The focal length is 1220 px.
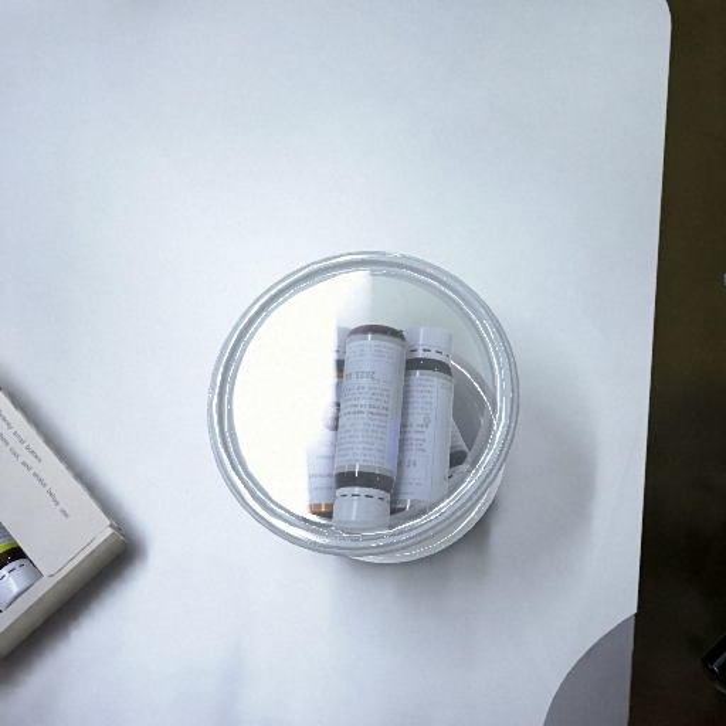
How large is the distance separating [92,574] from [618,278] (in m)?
0.260

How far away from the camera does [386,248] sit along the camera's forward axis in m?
0.554

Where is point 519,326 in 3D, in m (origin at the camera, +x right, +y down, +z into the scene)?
(0.068, -0.016, 0.532)

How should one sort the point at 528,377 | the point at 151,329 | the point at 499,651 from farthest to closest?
the point at 151,329
the point at 528,377
the point at 499,651

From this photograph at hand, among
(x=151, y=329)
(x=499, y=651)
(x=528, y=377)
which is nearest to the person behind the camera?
(x=499, y=651)

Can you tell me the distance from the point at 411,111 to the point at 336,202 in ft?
0.185

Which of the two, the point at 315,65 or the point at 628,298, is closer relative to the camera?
the point at 628,298

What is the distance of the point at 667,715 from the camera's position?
1.147m

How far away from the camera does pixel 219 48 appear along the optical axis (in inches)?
23.73

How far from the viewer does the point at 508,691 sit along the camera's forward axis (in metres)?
0.485

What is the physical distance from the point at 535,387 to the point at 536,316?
3.2 cm

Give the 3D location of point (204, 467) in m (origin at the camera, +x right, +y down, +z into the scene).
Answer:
(-0.069, 0.046, 0.536)

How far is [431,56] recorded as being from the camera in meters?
0.581

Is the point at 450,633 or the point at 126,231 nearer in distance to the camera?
the point at 450,633

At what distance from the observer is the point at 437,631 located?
497mm

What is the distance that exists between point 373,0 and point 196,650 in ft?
1.041

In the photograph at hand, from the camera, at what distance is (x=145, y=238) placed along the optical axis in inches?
22.70

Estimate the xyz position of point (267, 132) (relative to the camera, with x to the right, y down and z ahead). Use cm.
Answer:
(-4.6, -11.0, 58.3)

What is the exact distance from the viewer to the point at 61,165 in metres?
0.597

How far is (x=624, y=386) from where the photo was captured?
51.5 cm

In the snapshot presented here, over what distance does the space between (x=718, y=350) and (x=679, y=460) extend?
12.2cm

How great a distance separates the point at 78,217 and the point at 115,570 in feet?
0.564

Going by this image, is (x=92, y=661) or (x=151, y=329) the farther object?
(x=151, y=329)
